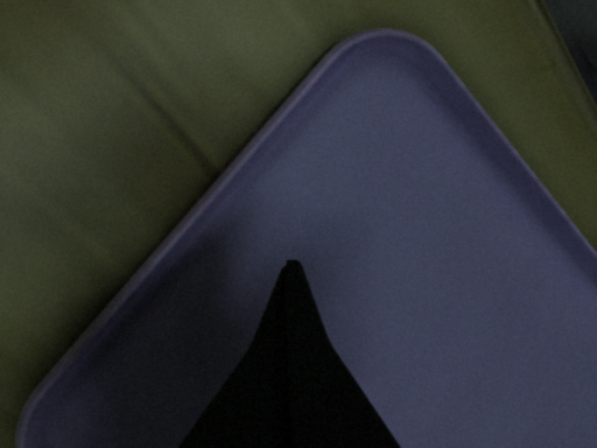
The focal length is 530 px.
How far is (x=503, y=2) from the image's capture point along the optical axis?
0.22 meters

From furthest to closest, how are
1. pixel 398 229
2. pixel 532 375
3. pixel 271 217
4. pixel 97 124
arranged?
1. pixel 532 375
2. pixel 398 229
3. pixel 271 217
4. pixel 97 124

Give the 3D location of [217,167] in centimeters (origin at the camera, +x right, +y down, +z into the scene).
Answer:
(-3.0, -2.1, 19.5)

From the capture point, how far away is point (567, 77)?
0.24m

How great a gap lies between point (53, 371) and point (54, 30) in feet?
0.37

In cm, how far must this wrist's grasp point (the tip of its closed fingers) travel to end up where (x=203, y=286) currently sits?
7.3

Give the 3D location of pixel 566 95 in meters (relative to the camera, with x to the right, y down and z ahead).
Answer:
(0.123, -0.059, 0.243)

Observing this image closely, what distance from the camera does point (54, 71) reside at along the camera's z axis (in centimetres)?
17.2

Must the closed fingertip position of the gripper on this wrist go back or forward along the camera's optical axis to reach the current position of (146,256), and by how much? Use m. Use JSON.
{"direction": "forward", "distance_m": 0.058}

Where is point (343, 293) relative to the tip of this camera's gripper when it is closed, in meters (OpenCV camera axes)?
(0.020, 0.015, 0.085)

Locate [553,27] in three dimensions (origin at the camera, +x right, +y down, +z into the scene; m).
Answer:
(0.112, -0.087, 0.234)

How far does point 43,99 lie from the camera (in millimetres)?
172

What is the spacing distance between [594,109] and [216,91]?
0.589 feet

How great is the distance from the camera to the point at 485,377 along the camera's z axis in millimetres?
255

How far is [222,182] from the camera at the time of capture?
0.605ft

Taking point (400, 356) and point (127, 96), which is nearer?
point (127, 96)

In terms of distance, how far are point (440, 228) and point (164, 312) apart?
120 mm

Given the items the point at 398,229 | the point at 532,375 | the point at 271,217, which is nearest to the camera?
the point at 271,217

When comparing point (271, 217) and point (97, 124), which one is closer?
point (97, 124)

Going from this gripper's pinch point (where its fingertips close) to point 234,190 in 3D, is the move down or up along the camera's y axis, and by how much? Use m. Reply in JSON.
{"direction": "up", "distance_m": 0.026}

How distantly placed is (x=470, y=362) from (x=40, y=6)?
22.6cm

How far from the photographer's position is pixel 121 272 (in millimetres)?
191

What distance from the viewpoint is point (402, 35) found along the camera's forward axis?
197mm

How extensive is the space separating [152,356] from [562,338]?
0.20m

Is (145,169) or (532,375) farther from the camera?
(532,375)

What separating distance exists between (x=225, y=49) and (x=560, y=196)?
171 mm

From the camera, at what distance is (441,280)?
23.6cm
